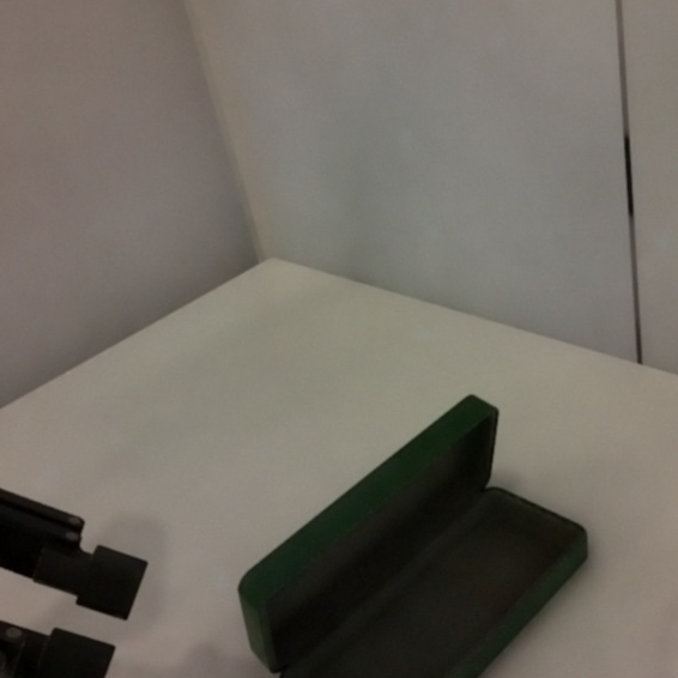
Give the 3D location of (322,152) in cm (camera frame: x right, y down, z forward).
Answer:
(-1.4, -16.0, 70.4)

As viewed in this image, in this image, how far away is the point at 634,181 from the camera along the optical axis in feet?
1.59

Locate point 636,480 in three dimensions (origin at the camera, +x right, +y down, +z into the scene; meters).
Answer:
(0.165, 0.079, 0.456)

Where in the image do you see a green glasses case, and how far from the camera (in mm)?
[385,653], 391 mm

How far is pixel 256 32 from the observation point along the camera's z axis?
0.69 m

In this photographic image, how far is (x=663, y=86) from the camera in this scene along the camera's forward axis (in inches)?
17.43

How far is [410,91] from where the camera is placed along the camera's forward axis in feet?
1.93

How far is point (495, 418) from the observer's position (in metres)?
0.42

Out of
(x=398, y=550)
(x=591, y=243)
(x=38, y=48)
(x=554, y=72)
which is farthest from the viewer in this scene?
(x=38, y=48)

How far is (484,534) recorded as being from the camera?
443 millimetres

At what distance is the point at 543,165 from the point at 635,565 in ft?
0.84

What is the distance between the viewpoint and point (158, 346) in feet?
2.38

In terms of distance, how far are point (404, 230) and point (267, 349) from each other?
5.88 inches

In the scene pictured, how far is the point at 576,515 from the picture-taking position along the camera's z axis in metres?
0.44

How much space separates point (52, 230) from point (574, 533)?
0.51 metres

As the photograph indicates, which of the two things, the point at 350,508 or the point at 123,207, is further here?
the point at 123,207

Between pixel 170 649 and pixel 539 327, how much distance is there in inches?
13.59

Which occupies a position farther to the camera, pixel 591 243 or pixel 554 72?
pixel 591 243
